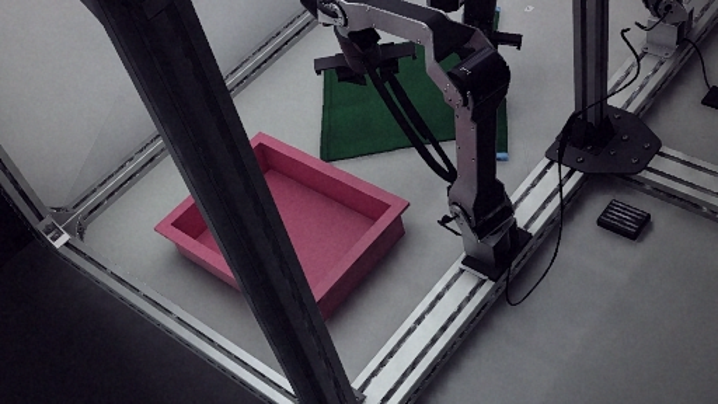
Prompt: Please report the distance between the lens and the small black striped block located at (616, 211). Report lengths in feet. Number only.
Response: 4.5

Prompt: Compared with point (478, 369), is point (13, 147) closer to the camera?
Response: No

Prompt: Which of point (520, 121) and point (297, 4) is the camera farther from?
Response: point (297, 4)

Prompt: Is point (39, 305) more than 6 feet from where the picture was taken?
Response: No

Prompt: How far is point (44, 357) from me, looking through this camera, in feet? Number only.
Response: 4.7

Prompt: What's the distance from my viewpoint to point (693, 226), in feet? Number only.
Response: 4.3

